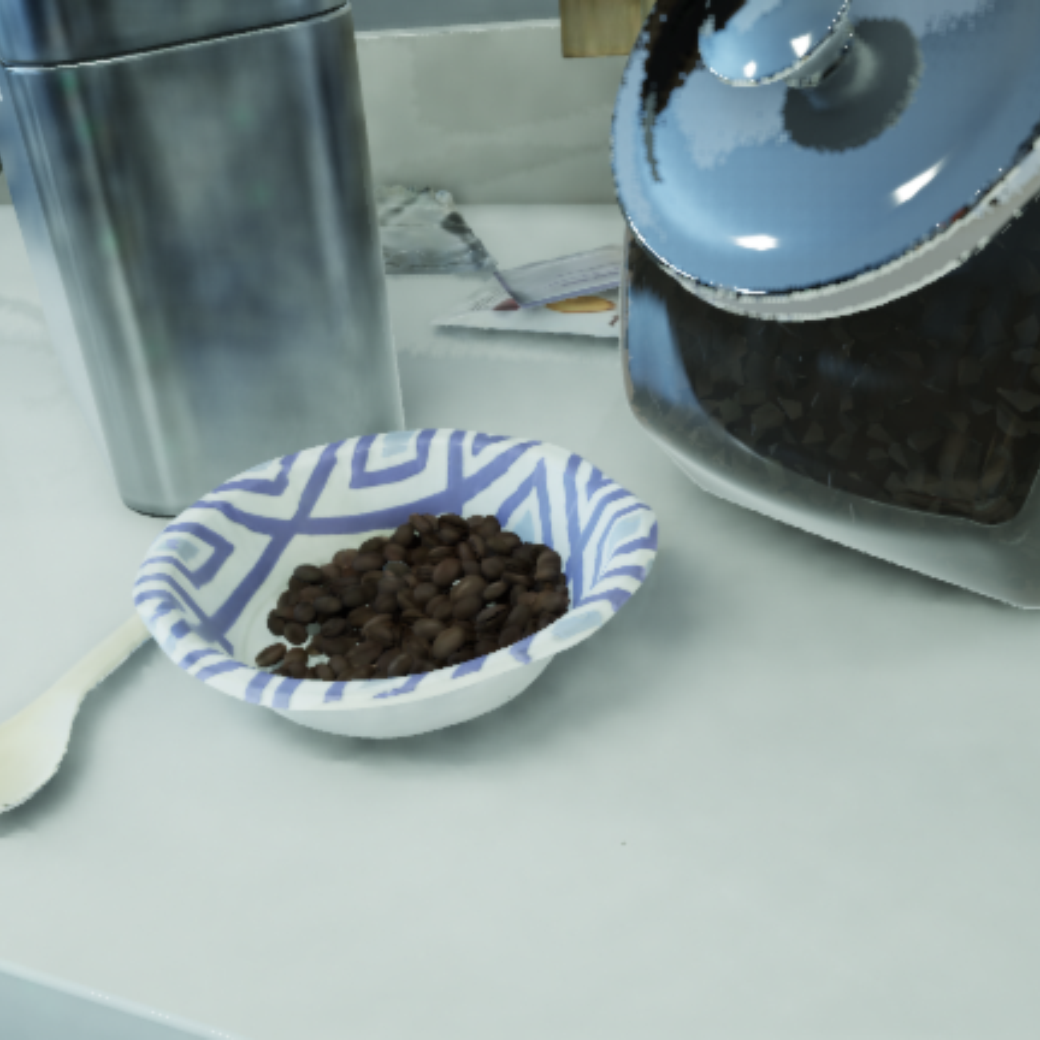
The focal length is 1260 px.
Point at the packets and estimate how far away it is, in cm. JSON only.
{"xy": [603, 304], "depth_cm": 59.4}
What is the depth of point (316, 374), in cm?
46.8
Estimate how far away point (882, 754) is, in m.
0.321
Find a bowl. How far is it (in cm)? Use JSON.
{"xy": [562, 499], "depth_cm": 39.7}
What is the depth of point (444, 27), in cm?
76.2
